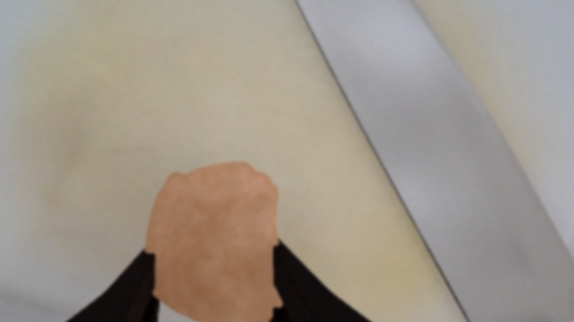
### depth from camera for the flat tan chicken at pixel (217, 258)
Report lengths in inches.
4.0

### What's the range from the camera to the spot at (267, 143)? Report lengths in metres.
0.155

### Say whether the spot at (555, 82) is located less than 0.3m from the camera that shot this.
Yep

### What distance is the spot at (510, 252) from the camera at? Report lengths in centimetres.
17.1

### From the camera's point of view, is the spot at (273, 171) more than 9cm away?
Yep

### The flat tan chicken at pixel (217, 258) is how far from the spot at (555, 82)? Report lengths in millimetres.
164

